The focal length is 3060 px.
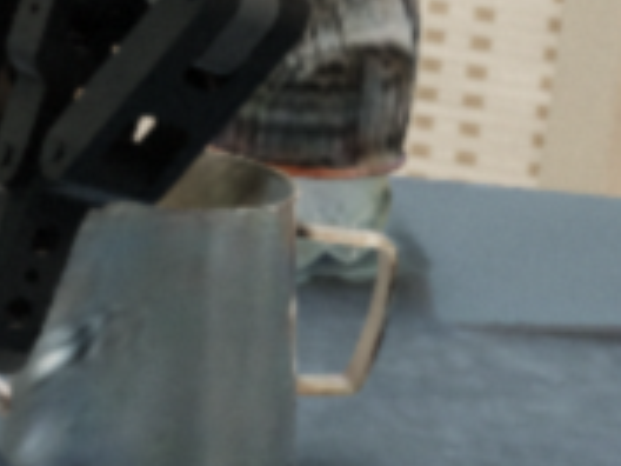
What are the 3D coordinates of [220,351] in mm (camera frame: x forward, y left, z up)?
(750, 22, -29)

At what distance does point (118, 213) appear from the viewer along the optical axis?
2.438ft

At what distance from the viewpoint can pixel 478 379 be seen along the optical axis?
885mm

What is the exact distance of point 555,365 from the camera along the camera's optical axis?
35.70 inches

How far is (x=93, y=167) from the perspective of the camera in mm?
603

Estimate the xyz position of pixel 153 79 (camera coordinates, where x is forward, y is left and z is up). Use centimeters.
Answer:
(58.7, 3.0, 2.9)

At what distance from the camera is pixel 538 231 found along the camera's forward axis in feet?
3.461

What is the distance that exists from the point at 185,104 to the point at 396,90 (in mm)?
367

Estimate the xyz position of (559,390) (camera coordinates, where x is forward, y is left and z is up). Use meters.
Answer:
(0.884, -0.072, -0.045)

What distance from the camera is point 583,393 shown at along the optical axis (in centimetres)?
88.3

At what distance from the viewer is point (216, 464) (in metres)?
0.755

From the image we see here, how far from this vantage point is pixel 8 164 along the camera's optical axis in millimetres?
617

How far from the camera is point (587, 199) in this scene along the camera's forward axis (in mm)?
1106

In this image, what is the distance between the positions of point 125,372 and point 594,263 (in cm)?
31.1
